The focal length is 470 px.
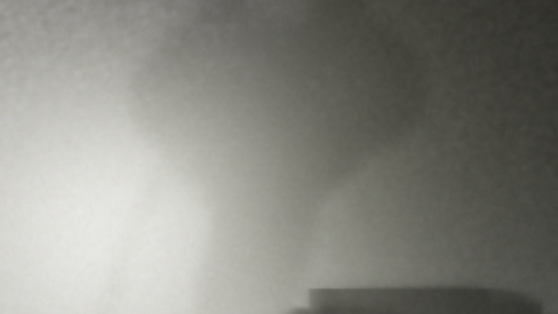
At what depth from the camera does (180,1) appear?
121 mm

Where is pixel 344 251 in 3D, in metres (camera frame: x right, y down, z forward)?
(0.014, 0.023, 0.114)

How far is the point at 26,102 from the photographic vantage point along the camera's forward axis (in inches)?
4.63

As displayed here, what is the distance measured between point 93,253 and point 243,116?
0.05m

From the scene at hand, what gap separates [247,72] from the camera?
0.389 ft

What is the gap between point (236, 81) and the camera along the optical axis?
0.12 m

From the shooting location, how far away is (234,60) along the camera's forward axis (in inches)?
4.68

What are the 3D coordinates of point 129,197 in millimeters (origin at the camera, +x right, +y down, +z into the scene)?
(-39, 10, 115)

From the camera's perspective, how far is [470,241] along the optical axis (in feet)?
0.38

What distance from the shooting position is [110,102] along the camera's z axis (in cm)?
11.8

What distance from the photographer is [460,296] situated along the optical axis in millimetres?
113

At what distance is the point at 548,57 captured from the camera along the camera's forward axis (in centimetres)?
11.9

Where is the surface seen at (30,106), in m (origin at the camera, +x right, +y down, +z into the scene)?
(-0.067, -0.013, 0.117)
